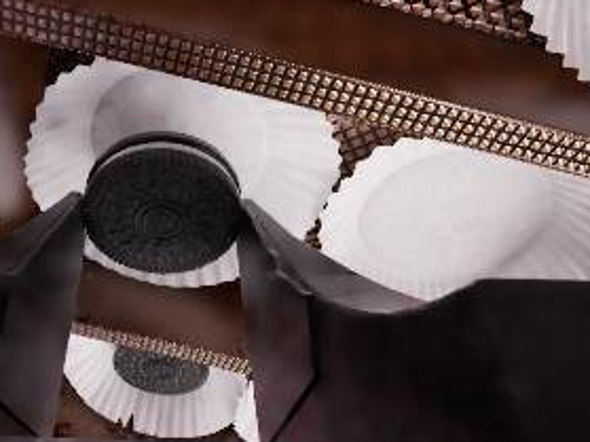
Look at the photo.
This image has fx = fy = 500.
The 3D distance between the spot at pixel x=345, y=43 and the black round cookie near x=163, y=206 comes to 6.1 cm.
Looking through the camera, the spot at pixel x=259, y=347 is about 12.1 cm away.
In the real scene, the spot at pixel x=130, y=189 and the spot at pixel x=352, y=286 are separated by 6.9 cm, point to point.
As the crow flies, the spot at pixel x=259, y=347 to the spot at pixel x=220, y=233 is 3.8 cm.
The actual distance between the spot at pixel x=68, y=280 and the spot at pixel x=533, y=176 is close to 15.0 cm.
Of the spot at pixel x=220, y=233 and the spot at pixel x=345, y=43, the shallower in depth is the spot at pixel x=345, y=43.
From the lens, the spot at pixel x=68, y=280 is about 11.9 cm away.
